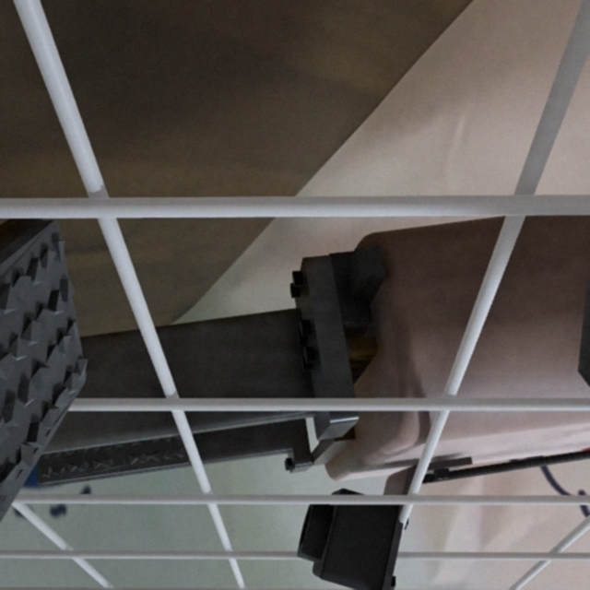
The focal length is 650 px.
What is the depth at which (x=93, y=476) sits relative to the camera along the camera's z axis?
21.5cm

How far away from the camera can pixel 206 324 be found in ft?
0.516

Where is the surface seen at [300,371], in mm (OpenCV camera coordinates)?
(1, 18, 154)

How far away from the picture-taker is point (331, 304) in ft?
0.461

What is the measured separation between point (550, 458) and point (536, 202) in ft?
0.522

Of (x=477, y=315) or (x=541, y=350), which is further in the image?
(x=541, y=350)

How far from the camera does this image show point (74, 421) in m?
0.149

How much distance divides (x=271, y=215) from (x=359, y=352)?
0.238 feet

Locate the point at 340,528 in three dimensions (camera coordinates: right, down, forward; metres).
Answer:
(0.012, 0.062, 0.172)

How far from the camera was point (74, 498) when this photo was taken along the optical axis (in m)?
0.155

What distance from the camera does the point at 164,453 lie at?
21.8cm

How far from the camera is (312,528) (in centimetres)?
17.5

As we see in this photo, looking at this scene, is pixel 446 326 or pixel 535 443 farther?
pixel 535 443

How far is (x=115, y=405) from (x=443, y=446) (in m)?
0.080

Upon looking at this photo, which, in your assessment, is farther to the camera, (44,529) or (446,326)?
(44,529)

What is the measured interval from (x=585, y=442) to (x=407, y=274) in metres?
0.113

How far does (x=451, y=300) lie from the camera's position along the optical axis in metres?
0.129
